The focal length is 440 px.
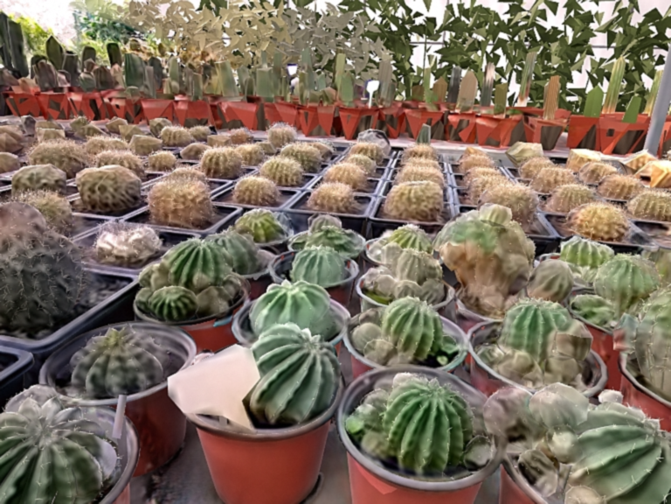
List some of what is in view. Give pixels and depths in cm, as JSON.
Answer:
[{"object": "beige label", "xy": [224, 387], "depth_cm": 29.1}]

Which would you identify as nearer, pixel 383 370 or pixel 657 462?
pixel 657 462

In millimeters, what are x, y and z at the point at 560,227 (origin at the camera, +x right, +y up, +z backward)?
(367, 41, -718)

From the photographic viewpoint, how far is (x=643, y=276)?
0.477 metres

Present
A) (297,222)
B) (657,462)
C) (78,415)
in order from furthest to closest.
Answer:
(297,222), (78,415), (657,462)

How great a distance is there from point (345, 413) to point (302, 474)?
0.056 meters

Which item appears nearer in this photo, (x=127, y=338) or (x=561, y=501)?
(x=561, y=501)

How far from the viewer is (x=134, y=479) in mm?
364

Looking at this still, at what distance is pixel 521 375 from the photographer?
37.0 cm

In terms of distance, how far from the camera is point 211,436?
0.992ft

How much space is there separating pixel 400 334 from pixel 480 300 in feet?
0.520

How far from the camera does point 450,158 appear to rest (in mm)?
1310

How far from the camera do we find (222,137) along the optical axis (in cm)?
125.1

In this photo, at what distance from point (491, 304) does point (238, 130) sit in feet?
3.598

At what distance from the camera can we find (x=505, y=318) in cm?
41.2

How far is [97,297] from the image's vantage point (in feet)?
1.483

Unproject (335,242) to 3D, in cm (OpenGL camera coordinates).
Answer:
(0.1, 1.3, -61.1)

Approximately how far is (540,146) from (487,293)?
86.8 cm
